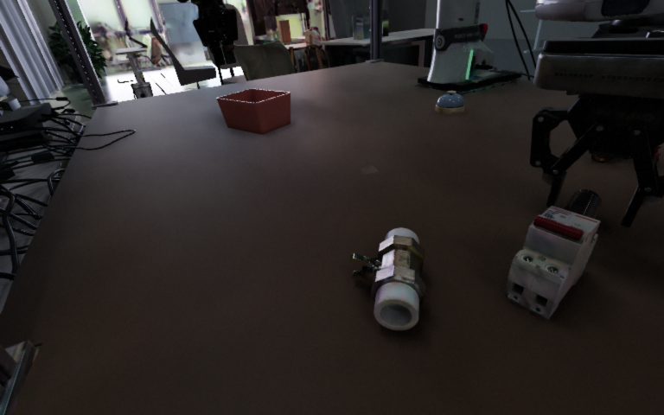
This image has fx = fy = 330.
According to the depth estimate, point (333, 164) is fifty-five centimetres from the camera.
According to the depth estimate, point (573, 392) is twenty-one centimetres from the camera.
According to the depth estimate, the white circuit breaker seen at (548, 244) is twenty-five centimetres from the camera.
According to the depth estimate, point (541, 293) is twenty-five centimetres from the camera.
